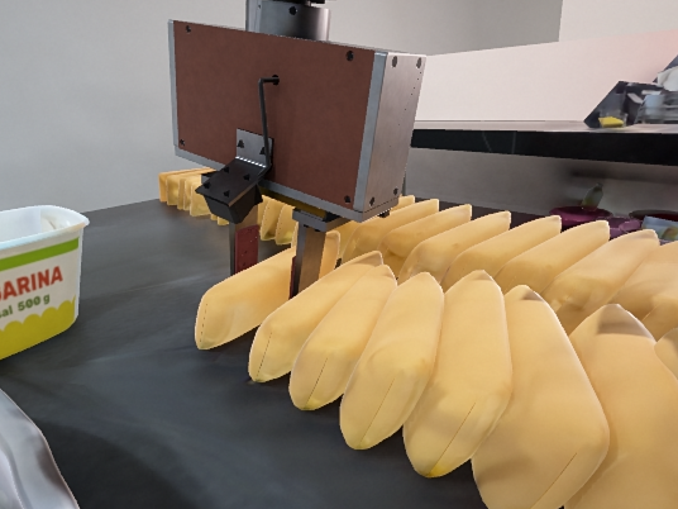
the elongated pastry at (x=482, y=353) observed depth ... 7 inches.
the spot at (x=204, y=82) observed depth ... 10 inches.
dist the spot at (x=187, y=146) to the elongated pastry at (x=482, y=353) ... 9 inches.
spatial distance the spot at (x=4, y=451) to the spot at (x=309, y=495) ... 4 inches.
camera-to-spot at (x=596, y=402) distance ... 6 inches.
